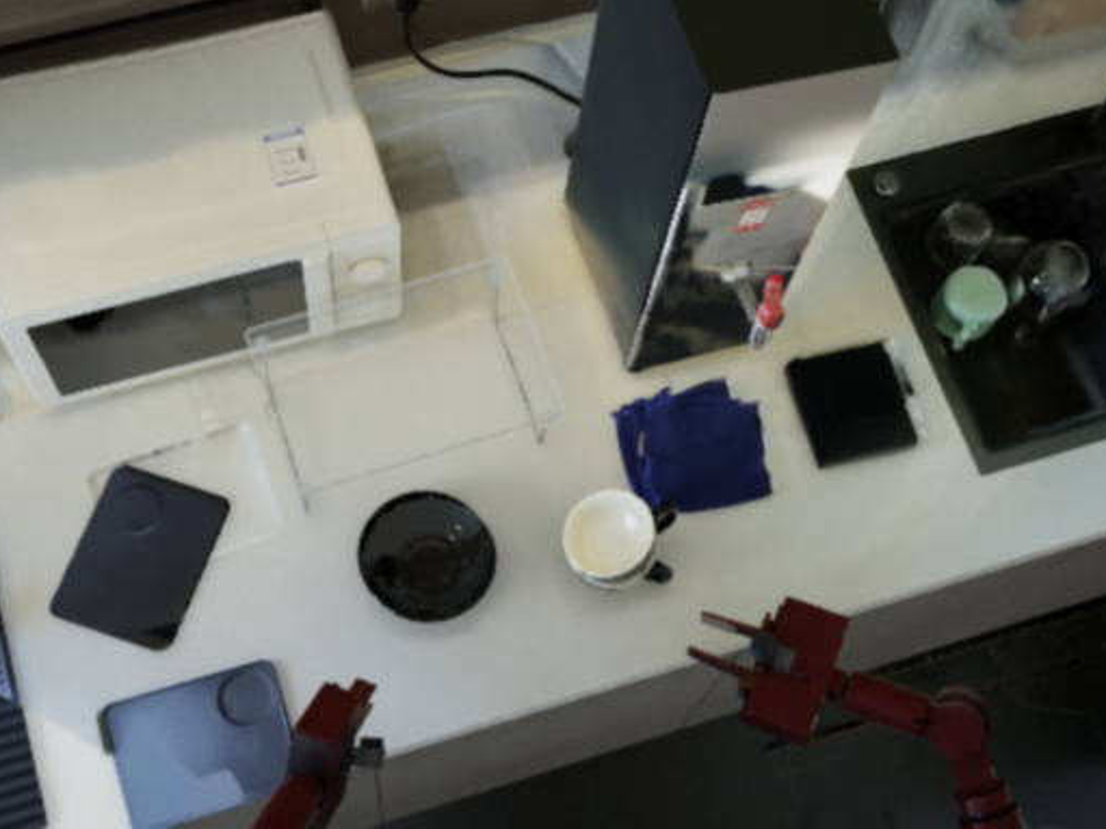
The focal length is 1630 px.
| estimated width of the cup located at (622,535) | 0.11 m |
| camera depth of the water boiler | 1.63 m |
